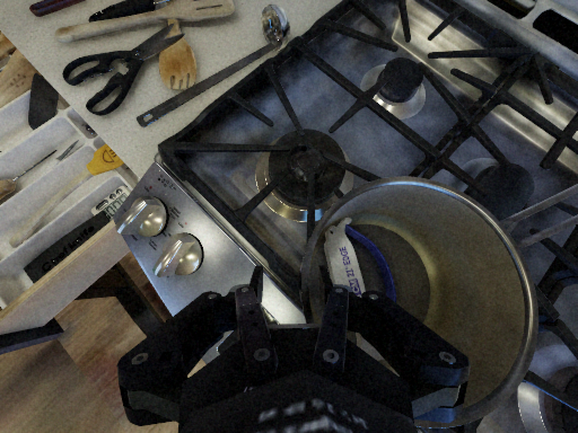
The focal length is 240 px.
| depth at the knife sharpener at (340,247) (centimetres) | 26 |
| camera-to-slotted wooden turner at (224,9) distance (centimetres) | 40 |
| camera depth of the drawer at (22,323) (centimetres) | 39 |
| the range knob at (140,219) or the black stove grate at (505,43) farther away | black stove grate |
| depth to the wooden slotted spoon at (169,61) (centimetres) | 39 |
| the ladle at (272,16) observed depth (centimetres) | 39 |
| farther one between the spot at (523,226) and the spot at (559,413) | spot at (523,226) |
| farthest of the spot at (428,284) and the spot at (160,135) | spot at (160,135) |
